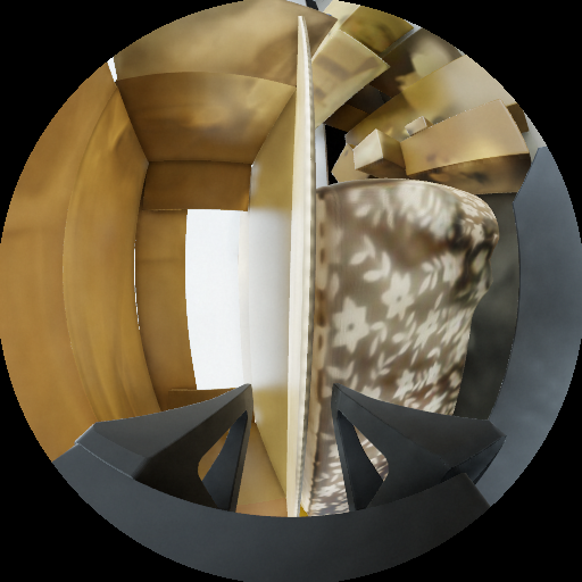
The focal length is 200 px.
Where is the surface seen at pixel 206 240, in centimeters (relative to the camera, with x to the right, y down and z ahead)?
(-25.3, -15.1, 55.7)

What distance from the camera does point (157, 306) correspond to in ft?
1.00

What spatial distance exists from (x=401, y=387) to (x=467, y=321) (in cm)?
13.6

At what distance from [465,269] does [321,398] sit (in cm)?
19.1

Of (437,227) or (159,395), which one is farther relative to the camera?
(159,395)

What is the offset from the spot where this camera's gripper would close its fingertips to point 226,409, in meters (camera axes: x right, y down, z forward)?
(-0.021, -0.014, -0.037)

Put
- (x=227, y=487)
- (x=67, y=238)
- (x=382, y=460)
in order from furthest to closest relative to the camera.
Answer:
(x=382, y=460)
(x=67, y=238)
(x=227, y=487)

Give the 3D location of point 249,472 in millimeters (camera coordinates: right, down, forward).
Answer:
(-68, 298, 235)

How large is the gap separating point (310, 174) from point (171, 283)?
339 mm

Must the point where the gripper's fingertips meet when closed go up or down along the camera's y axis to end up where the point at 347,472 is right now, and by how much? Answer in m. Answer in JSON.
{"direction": "down", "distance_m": 0.018}

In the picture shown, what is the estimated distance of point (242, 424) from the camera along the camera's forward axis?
0.238 feet

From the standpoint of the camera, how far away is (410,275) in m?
0.14

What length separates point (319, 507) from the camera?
0.18 meters

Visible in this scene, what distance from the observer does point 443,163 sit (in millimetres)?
229

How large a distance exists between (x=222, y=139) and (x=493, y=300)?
0.61 meters

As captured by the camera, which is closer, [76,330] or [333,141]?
[76,330]

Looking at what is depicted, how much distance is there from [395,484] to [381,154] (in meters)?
0.41

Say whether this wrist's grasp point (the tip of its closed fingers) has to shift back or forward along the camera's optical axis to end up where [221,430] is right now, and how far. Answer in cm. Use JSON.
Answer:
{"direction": "back", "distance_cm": 4.4}

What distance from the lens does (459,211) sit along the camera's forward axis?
0.444 feet

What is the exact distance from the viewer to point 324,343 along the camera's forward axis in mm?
141

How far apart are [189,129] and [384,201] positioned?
27.0 centimetres

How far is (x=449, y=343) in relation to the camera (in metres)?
0.19

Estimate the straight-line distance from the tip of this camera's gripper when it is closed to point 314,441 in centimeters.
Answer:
11.9

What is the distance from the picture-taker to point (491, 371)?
10.88 inches

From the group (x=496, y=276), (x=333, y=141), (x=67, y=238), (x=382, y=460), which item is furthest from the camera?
(x=333, y=141)

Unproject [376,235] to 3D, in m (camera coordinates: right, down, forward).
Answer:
(0.061, -0.039, 0.132)

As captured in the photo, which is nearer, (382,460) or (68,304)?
(68,304)
